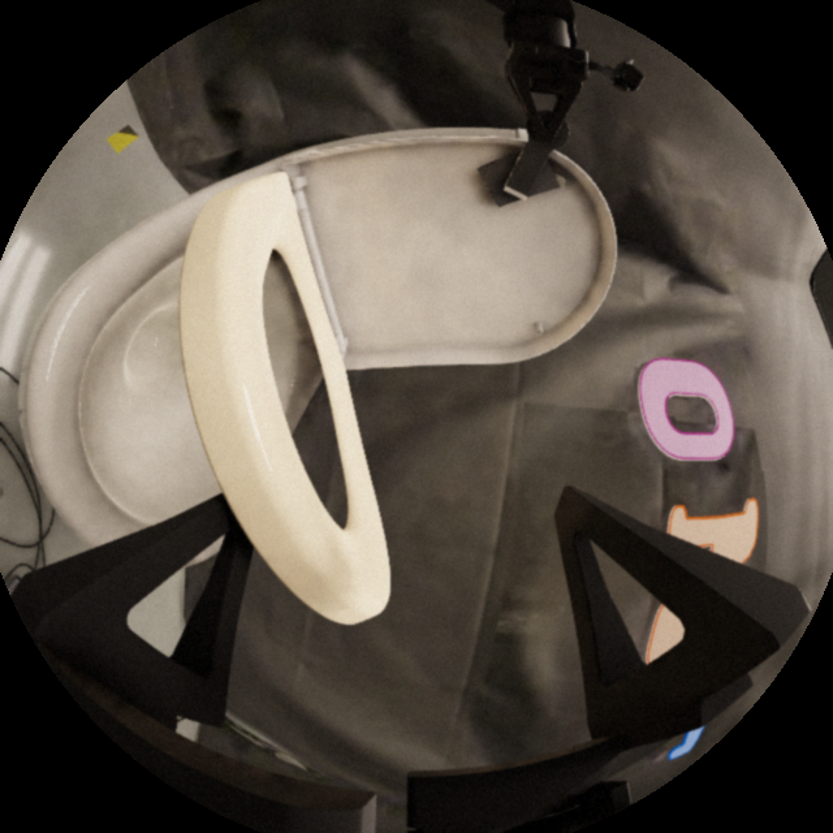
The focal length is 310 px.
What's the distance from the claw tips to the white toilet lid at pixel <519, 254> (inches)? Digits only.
14.8

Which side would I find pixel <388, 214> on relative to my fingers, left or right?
left

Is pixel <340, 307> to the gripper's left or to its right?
left

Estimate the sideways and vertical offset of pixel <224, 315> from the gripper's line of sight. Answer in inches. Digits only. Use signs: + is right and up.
-1.9, +2.3

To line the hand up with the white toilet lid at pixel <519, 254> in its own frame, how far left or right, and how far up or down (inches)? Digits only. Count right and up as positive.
+5.4, +3.5

